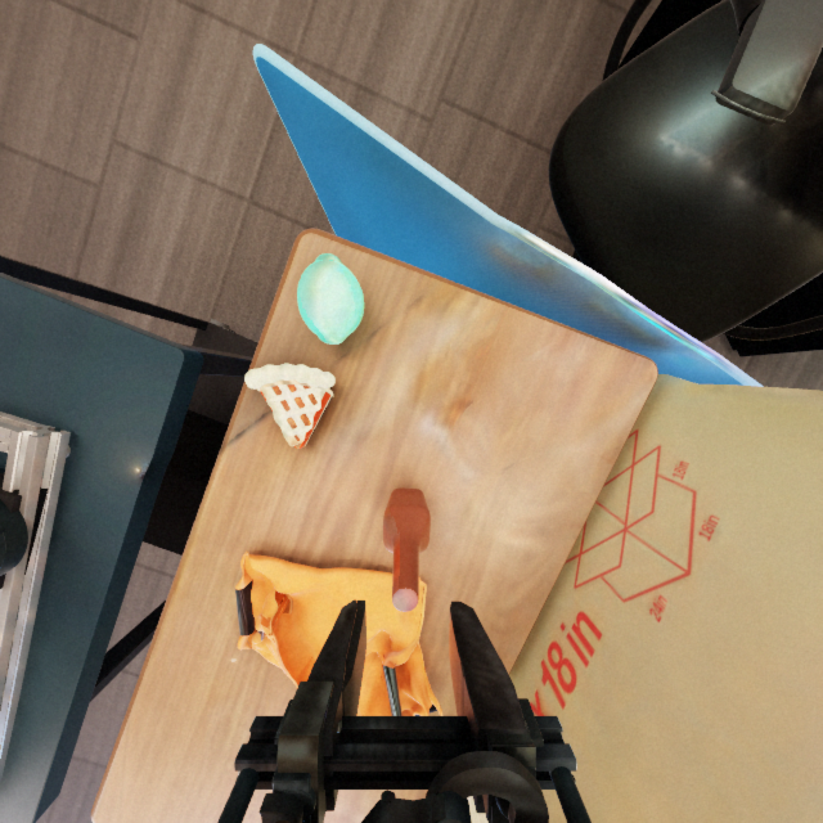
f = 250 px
Robot, how far up or down in your own frame do you need to shift to line up with the turquoise toy lemon at (337, 292)? Round it. Spell it out.
=> Up seventeen centimetres
Is the toy pie slice at (301, 390) still farther away than 6.7 centimetres along the line the tool tip is pointing? Reply YES or NO.
=> YES
Do I correct left or right to get aligned with the toy pie slice at (301, 390)?
=> Left
What's the straight-line gap from fingertip to the reddish-brown toy bottle at (414, 526)? Round it. Spell it out.
=> Six centimetres
